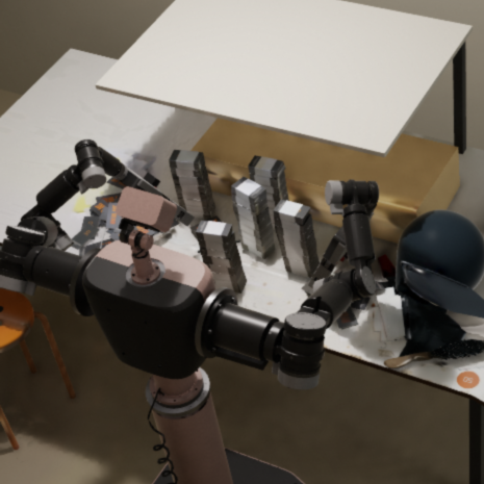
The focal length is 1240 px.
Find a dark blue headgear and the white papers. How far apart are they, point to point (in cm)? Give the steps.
Dark blue headgear: pixel (434, 237), depth ≈ 330.3 cm
White papers: pixel (391, 316), depth ≈ 341.5 cm
Difference across the image ≈ 23.8 cm
Depth difference = 341.5 - 330.3 = 11.2 cm
Distance = √(difference across the image² + depth difference²) = √(23.8² + 11.2²) = 26.3 cm
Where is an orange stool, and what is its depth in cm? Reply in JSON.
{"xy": [14, 328], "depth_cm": 392.2}
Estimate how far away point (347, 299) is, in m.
2.895
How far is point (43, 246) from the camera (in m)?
3.155
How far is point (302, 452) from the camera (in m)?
4.063
